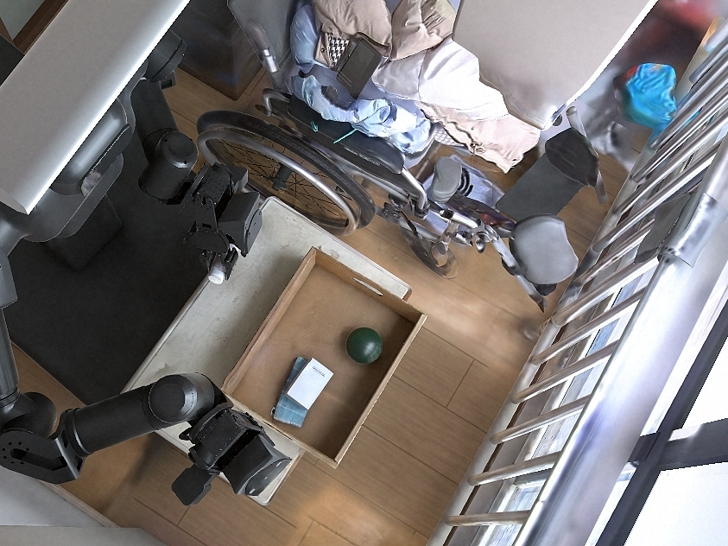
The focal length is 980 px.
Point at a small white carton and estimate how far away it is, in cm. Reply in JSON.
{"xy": [319, 377], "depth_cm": 198.4}
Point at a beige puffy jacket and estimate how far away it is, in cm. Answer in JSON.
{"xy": [435, 13], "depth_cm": 186.1}
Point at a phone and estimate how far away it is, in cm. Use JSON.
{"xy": [364, 68], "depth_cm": 197.0}
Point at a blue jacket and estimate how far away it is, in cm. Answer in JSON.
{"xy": [392, 119], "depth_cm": 197.8}
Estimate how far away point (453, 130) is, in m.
2.10
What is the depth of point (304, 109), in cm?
202.9
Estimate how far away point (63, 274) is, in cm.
227.0
